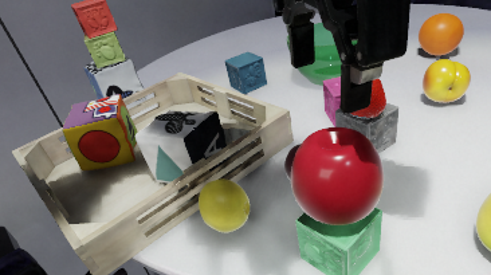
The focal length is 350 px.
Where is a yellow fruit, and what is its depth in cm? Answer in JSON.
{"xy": [436, 89], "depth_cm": 48.6}
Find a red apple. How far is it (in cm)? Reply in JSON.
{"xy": [329, 179], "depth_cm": 25.5}
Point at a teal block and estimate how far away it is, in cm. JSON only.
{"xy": [243, 67], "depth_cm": 62.6}
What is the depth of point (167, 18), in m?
1.201
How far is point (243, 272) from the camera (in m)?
0.338
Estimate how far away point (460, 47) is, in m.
0.652
